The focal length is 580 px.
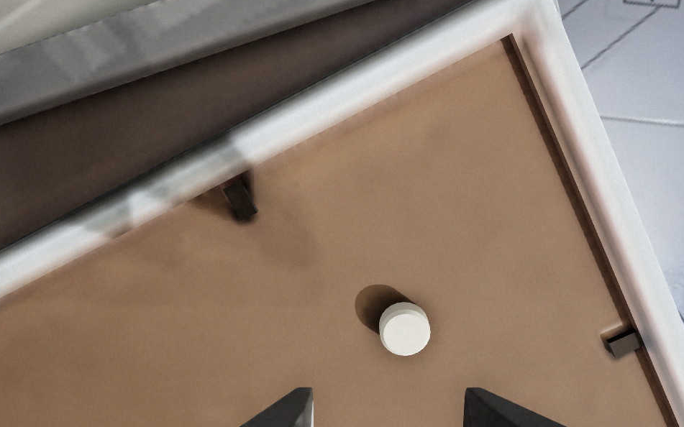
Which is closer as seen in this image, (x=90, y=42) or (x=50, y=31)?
(x=90, y=42)

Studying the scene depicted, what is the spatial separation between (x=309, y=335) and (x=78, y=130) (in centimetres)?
8.4

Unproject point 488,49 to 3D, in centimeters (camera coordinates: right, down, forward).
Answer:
(3.1, -3.4, 12.1)

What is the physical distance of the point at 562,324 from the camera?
13.6 cm

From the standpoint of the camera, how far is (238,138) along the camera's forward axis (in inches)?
4.88

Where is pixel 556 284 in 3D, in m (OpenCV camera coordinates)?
(0.050, 0.016, 0.134)

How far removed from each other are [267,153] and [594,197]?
0.07m

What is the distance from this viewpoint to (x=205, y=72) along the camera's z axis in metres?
0.15

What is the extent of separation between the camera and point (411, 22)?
14.9 centimetres

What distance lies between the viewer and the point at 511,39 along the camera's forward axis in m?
0.12

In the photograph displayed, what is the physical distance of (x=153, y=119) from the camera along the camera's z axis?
6.16 inches

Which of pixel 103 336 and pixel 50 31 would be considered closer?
pixel 103 336

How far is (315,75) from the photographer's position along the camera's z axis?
153 mm

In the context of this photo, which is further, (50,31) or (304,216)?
(50,31)

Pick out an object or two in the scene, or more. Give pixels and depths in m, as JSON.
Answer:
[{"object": "short white cylinder", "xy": [401, 338], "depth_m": 0.132}]

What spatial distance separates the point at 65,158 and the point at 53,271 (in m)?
0.04

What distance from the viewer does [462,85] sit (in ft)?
0.40

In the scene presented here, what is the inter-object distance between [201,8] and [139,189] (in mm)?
50
